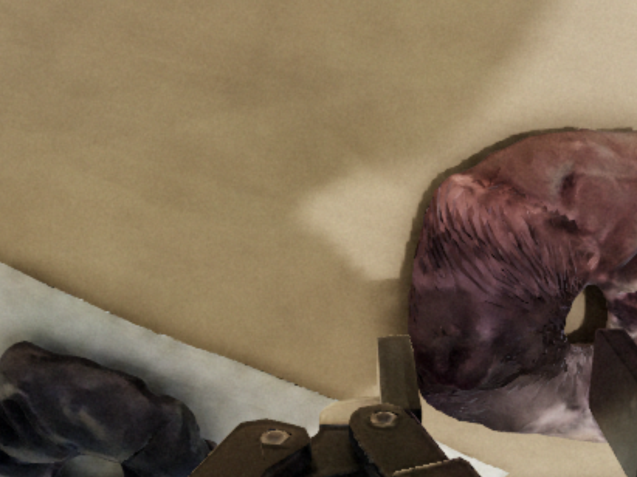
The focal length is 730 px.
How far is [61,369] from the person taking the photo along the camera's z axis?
19.5cm

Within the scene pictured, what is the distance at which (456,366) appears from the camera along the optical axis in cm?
19.3

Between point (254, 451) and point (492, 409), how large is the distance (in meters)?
0.122

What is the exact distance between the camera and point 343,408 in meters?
0.137

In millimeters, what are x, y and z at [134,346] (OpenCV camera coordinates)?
(-54, 31, 206)

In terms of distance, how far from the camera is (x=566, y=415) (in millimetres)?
205

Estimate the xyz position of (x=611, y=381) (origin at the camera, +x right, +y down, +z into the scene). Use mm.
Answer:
(64, 32, 149)

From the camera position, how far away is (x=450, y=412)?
217mm

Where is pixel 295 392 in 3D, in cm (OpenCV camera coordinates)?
(-0.7, 4.7, 21.9)

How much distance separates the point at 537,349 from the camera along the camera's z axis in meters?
0.198

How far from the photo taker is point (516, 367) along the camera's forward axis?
202 mm

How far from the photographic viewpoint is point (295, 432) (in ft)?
0.387

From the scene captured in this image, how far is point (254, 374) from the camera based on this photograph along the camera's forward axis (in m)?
0.214
